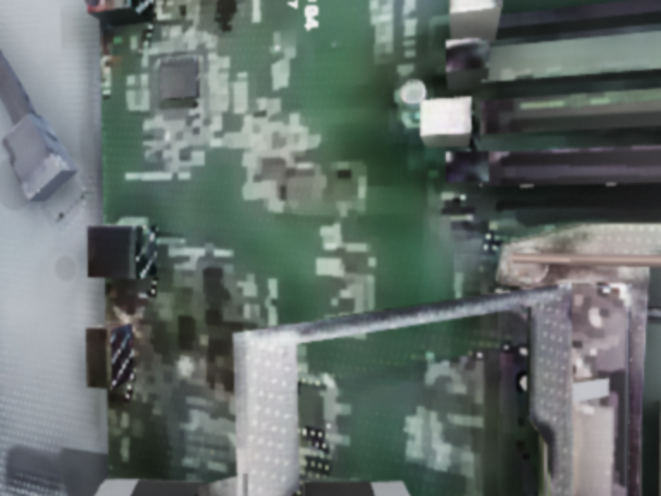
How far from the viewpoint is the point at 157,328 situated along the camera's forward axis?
13.1cm

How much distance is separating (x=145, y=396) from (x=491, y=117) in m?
0.100

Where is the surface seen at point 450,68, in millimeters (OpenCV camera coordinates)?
(20, -31, 97)

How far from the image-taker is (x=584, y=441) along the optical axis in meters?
0.100

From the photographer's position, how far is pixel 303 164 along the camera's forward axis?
12.0 cm

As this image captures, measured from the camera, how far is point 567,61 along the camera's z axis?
10.1 cm

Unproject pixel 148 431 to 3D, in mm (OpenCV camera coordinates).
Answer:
(-45, 45, 133)

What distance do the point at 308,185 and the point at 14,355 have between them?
0.106 meters

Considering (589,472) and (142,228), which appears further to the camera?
(142,228)

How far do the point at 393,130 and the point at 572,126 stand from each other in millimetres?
33

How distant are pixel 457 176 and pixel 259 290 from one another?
0.168 feet

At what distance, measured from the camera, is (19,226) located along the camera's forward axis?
0.501ft

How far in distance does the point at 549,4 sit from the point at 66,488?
0.169m

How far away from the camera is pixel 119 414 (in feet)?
0.442

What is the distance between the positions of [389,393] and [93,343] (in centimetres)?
6.8

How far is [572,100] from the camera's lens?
0.101 meters

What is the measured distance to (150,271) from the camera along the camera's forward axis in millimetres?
127

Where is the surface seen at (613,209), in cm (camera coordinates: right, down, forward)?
(5.1, -0.7, 10.8)

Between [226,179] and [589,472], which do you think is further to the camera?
[226,179]

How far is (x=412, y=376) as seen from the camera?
0.118 meters
